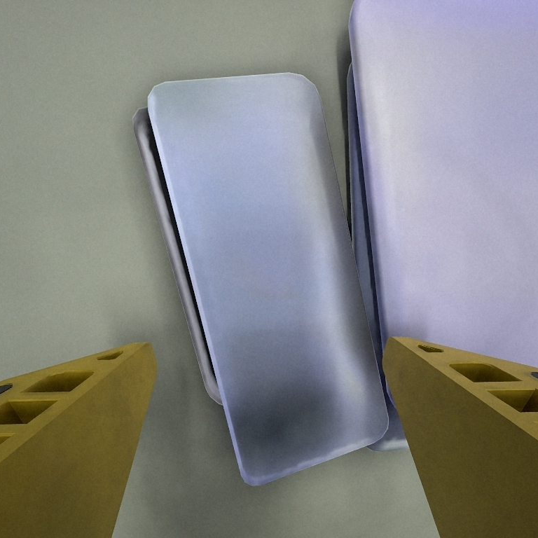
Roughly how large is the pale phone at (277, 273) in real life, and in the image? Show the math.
True span ≈ 16.0 cm
Endpoints: (227, 77), (325, 460)
Span in pixels = √((325 - 227)² + (460 - 77)²) = 395 px
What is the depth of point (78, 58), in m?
0.116
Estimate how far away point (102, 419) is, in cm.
6.7
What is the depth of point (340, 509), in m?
0.156
